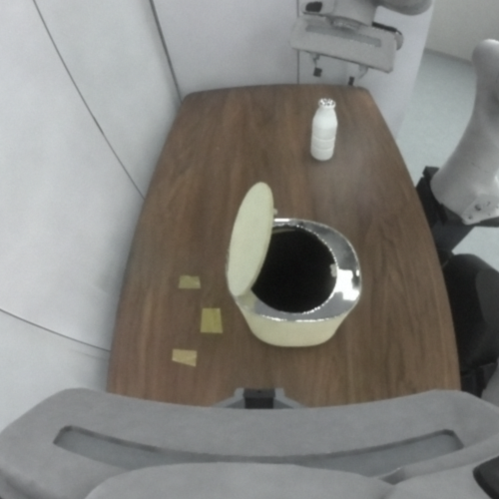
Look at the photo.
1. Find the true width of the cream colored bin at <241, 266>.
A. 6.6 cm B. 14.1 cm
B
